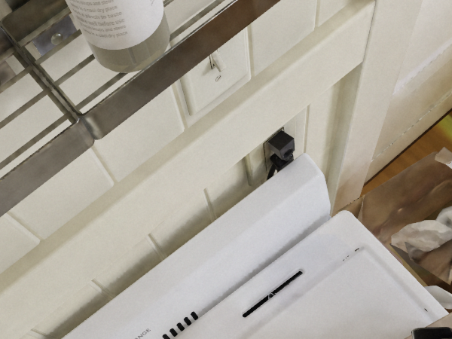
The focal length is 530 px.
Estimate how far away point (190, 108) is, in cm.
47.4
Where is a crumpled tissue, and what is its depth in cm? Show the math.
Pixel: (423, 230)
Edges: (426, 220), (438, 247)
Size in the image = sqrt((438 - 426)**2 + (247 - 220)**2) = 30 px
Physical size ~ 4.7 cm
Distance = focal length * physical size / size in the image = 530 * 4.7 / 30 = 83.0 cm
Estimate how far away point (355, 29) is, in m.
0.546
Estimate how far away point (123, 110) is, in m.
0.267
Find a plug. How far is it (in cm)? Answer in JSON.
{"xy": [277, 142], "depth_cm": 61.8}
